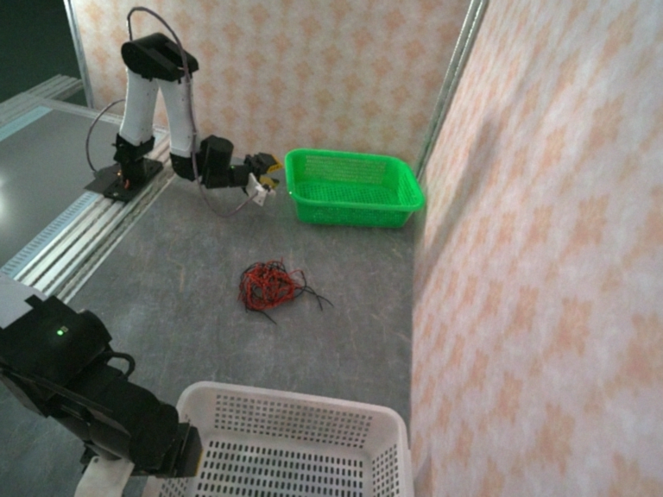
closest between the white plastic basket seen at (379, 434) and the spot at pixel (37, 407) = the spot at pixel (37, 407)
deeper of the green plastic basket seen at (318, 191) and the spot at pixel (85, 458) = the green plastic basket seen at (318, 191)
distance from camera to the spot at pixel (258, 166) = 41 in
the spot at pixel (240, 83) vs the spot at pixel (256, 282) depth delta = 15 in
